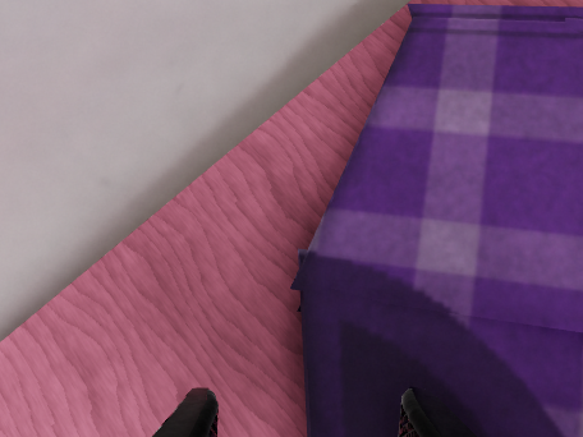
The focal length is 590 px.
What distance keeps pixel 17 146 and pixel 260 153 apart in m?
0.070

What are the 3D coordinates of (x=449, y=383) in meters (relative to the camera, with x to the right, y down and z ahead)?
(0.037, 0.039, 0.140)

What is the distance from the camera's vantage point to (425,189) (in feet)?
0.510

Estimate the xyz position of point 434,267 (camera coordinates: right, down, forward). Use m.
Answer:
(0.035, 0.012, 0.147)

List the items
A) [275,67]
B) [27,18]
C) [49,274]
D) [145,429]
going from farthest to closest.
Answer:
[275,67]
[49,274]
[145,429]
[27,18]

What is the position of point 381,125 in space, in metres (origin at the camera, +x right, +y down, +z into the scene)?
(0.025, -0.026, 0.165)

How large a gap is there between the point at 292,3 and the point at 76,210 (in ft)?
0.323

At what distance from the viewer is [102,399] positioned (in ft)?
0.537

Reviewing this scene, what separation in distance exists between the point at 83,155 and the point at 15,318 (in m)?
0.067

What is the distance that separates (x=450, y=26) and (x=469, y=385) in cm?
10.2

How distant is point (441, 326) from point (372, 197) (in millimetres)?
38

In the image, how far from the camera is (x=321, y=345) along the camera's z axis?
0.483 feet

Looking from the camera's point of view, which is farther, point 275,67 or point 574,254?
point 275,67

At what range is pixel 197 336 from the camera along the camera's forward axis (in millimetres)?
167

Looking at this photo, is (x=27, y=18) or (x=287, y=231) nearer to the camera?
(x=27, y=18)

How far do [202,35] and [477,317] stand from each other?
0.367ft

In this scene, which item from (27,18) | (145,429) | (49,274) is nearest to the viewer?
(27,18)

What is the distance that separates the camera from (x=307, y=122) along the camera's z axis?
18.8 cm

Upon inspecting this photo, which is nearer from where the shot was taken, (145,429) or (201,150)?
(145,429)

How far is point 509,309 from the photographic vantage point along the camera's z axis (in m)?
0.141

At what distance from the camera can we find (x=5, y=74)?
0.136m

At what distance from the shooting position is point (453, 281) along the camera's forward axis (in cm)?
14.5

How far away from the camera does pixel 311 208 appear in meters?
0.177
